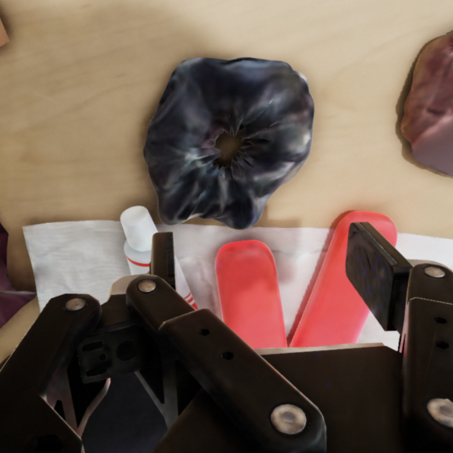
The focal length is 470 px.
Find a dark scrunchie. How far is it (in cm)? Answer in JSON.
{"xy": [270, 107], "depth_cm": 22.8}
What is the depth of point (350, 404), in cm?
8.6
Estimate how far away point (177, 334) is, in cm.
9.6
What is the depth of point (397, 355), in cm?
9.9
